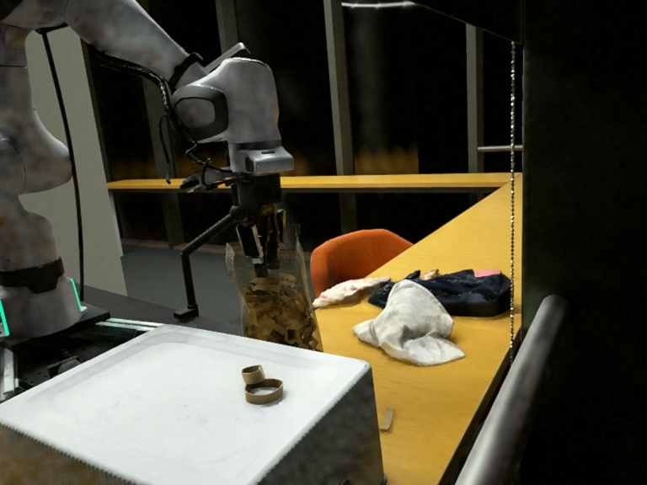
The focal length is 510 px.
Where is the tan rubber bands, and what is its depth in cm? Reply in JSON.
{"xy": [277, 395], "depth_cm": 54.4}
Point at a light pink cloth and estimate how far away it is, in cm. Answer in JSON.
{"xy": [344, 294], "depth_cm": 123.7}
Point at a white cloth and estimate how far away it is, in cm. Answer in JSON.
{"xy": [394, 330], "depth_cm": 97.3}
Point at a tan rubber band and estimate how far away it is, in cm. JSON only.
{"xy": [249, 375], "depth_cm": 55.5}
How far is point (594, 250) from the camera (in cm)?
67.2
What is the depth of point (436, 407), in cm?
77.6
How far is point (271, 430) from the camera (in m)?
0.484
